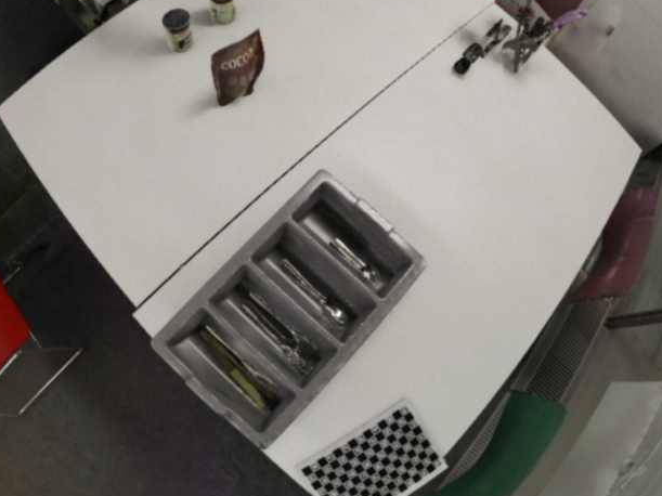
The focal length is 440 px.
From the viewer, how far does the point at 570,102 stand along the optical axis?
1245mm

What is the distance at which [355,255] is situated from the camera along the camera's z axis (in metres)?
1.013

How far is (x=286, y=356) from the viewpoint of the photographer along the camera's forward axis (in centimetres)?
92.6

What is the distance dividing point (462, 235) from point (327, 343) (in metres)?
0.441

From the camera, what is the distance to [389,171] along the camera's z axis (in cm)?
108.0

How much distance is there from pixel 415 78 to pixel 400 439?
3.120ft

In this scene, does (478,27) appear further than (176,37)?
Yes

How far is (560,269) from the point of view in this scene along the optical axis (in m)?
1.096

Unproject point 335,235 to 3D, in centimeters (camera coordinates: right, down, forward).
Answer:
(1.0, -2.9, 101.6)

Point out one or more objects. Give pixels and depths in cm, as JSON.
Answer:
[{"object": "plum chair", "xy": [622, 264], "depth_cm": 117.6}, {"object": "grey cutlery tray", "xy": [307, 208], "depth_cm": 98.1}]

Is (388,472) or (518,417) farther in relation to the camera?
(518,417)

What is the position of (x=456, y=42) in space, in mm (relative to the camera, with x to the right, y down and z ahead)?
(398, -637, 1222)

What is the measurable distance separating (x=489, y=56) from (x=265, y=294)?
39.24 inches

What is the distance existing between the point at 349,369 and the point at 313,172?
0.473 meters

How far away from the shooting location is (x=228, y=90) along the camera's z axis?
1019mm

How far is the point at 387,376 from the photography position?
96.3 cm

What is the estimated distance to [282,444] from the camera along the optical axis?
89.3cm

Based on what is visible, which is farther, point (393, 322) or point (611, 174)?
point (611, 174)
